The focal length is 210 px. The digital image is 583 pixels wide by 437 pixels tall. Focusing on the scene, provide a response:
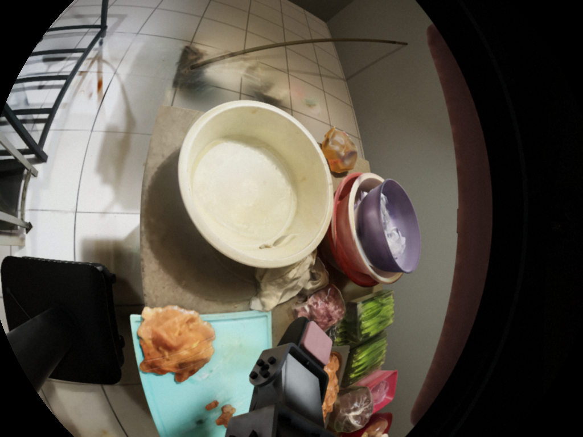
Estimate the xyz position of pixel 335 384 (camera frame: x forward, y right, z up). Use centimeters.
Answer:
(44.9, 11.9, -45.3)

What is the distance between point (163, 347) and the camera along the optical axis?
0.935ft

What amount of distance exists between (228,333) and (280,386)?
15.21 inches

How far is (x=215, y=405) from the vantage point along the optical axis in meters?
0.317

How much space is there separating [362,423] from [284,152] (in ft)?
2.595

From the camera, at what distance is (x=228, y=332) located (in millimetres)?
389

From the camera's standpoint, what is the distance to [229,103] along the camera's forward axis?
1.181 feet

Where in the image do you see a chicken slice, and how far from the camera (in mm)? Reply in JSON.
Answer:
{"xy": [175, 358], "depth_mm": 293}

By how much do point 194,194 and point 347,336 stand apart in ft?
1.780

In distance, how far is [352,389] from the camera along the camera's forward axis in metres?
0.479

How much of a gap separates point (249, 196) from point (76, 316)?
86.5 centimetres

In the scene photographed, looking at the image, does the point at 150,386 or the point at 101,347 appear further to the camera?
the point at 101,347

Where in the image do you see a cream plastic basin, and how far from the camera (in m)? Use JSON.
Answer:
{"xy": [275, 189], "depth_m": 0.523}

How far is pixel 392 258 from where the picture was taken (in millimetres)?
397

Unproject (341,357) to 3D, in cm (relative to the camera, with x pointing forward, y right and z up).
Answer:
(49.1, 13.8, -38.3)

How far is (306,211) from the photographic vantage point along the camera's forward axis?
0.512 meters

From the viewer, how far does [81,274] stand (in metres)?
0.513

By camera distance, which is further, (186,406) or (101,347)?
(101,347)

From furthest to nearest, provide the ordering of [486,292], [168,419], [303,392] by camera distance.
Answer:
1. [168,419]
2. [303,392]
3. [486,292]
